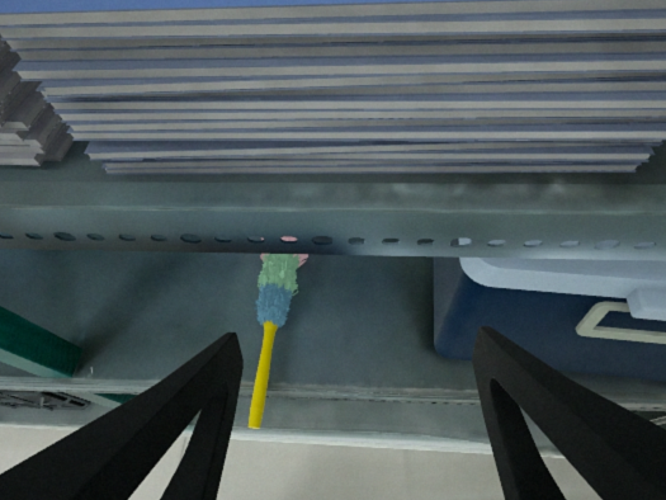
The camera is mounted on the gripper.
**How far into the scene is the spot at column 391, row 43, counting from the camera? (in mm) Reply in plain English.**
I'd estimate 146 mm.

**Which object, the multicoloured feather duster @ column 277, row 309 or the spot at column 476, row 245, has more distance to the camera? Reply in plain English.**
The multicoloured feather duster @ column 277, row 309 is the more distant one.

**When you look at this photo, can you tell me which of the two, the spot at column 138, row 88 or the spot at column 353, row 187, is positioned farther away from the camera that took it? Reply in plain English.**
Probably the spot at column 353, row 187.

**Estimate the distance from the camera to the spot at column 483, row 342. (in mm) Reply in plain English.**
Roughly 101 mm from the viewpoint.

